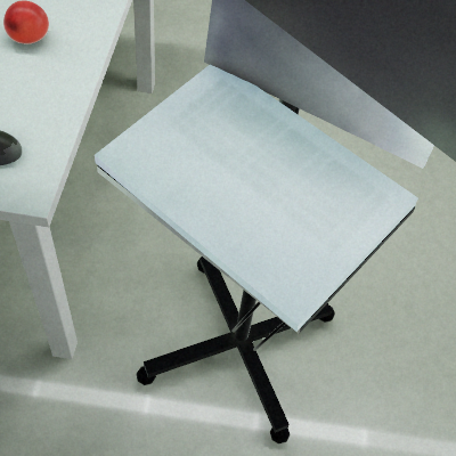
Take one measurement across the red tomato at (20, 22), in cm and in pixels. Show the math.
Actual size: about 7.6 cm
Edges: (3, 22), (49, 22)
Size in pixels = 49 - 3 = 46 px
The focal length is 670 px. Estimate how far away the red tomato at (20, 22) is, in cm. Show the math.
Distance = focal length * actual size / size in pixels = 670 * 7.6 / 46 = 110.7 cm
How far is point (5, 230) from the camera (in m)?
1.866
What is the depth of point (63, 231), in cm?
188.5
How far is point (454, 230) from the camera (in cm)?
204.2
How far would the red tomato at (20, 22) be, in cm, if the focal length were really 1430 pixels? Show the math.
Distance = focal length * actual size / size in pixels = 1430 * 7.6 / 46 = 236.3 cm
